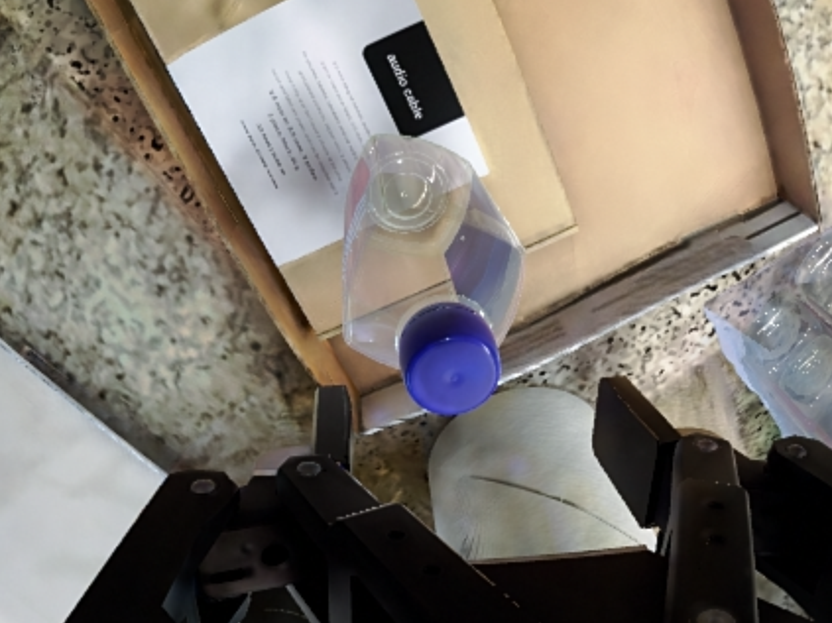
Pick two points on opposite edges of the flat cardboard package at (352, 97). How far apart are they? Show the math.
Physical size ~ 16.1 cm
Edge pixels: (220, 163), (501, 23)
Size in pixels = sqrt((501 - 220)**2 + (163 - 23)**2) = 314 px
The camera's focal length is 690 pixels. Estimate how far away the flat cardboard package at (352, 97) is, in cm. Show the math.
Depth = focal length * physical size / size in pixels = 690 * 16.1 / 314 = 35.4 cm
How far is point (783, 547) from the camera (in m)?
0.112
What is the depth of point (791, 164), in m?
0.357
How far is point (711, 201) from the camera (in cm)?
39.1
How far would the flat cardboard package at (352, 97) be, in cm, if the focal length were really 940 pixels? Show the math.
Depth = focal length * physical size / size in pixels = 940 * 16.1 / 314 = 48.2 cm
